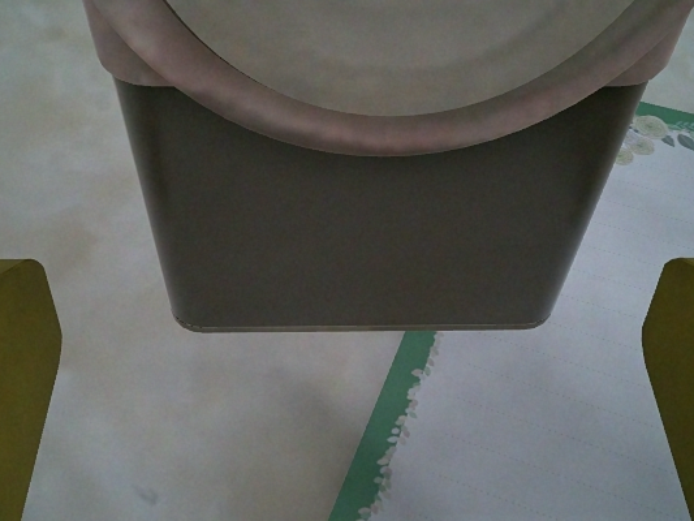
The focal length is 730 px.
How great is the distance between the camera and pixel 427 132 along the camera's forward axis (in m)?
0.07

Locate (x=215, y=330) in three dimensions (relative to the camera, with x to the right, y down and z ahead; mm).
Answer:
(-18, 9, 99)

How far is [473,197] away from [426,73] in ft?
0.08

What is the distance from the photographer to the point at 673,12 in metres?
0.06

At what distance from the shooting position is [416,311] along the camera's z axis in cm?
9.6

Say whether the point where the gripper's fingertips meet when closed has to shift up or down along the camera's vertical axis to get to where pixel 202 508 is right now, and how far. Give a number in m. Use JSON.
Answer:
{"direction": "down", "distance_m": 0.057}

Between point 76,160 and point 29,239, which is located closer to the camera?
point 29,239

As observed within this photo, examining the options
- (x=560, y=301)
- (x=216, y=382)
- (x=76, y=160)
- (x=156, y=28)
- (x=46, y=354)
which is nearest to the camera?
(x=156, y=28)

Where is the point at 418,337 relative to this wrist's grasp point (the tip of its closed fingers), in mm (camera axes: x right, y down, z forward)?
(19, 18, 124)

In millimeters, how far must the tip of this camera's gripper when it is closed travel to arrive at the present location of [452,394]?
120

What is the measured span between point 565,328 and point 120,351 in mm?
130

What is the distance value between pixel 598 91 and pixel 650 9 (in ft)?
0.04

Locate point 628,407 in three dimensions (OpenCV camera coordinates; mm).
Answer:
(76, 40, 199)

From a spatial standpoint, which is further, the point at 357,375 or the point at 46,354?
the point at 357,375

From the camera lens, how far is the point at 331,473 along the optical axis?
0.18 m

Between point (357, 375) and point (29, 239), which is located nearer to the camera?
point (357, 375)

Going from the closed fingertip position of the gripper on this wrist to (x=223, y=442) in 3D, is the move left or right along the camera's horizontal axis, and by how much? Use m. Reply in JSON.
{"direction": "left", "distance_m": 0.034}

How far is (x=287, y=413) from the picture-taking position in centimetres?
19.6

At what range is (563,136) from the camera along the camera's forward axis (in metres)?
0.07

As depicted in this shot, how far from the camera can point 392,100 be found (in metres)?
0.06

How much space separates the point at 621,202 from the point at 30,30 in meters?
0.25

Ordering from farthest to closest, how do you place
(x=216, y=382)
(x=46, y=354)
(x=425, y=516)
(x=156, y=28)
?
1. (x=216, y=382)
2. (x=425, y=516)
3. (x=46, y=354)
4. (x=156, y=28)

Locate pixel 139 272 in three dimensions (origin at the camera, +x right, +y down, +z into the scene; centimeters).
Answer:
(-6.5, 0.4, 22.5)

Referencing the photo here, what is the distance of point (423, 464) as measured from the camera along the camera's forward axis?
7.34 inches

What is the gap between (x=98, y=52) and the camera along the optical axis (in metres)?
0.07

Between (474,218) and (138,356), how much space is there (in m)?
0.15

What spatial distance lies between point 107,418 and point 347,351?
68 millimetres
